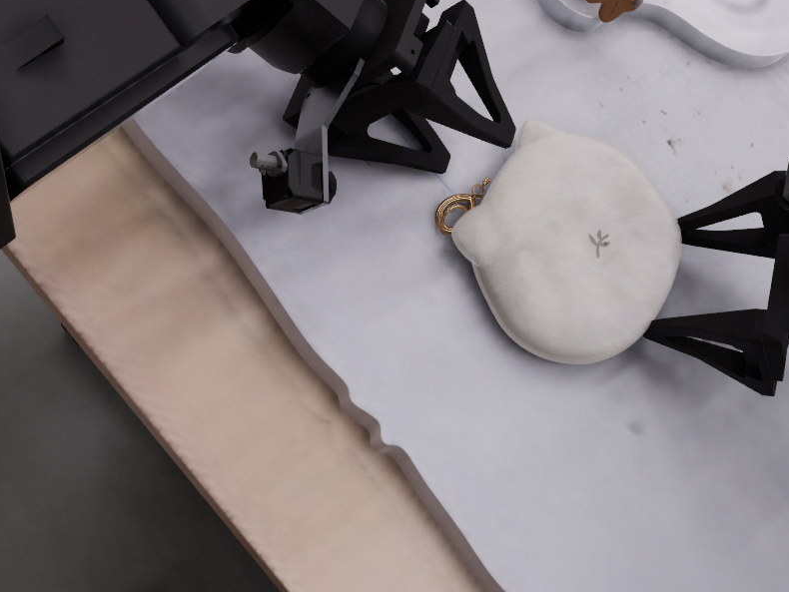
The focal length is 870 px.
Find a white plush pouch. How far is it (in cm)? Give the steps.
Pixel: (572, 222)
Endpoints: (498, 172), (649, 326)
Size in pixels = sqrt((649 - 498)^2 + (326 - 172)^2) = 216 px
True size: about 12.7 cm
Distance from the camera = focal length * true size / size in pixels = 870 * 12.7 / 216 = 51.2 cm
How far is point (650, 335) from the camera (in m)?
0.530
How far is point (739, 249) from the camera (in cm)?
55.3
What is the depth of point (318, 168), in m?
0.430
